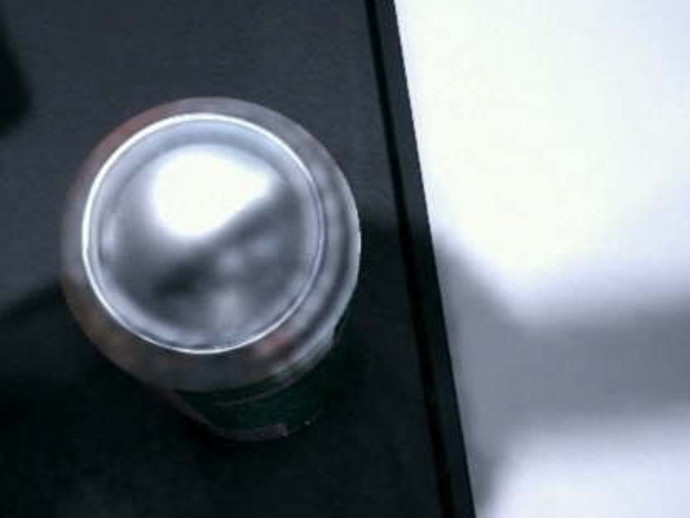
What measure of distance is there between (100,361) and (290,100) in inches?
3.67

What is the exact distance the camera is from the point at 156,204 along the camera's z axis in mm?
198

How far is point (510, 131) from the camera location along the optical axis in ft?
1.122

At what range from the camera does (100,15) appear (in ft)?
1.122

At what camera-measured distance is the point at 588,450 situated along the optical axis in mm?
321

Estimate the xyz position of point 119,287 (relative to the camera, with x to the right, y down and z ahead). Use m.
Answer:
(-0.038, 0.005, 0.192)

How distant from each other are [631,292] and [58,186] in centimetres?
16.7

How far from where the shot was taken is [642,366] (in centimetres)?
32.7

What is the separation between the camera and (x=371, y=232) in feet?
1.077

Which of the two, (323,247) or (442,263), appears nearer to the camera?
(323,247)

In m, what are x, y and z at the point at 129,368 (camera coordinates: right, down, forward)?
(-0.036, 0.018, 0.190)

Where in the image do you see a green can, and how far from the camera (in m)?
[234,325], 0.192 m

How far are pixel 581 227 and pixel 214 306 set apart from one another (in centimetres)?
16.9

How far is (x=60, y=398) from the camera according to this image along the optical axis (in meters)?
0.317

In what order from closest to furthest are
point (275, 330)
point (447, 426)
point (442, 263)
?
point (275, 330) < point (447, 426) < point (442, 263)

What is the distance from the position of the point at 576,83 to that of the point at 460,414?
104 millimetres

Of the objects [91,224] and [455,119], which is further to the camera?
[455,119]

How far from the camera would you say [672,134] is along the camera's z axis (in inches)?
13.47
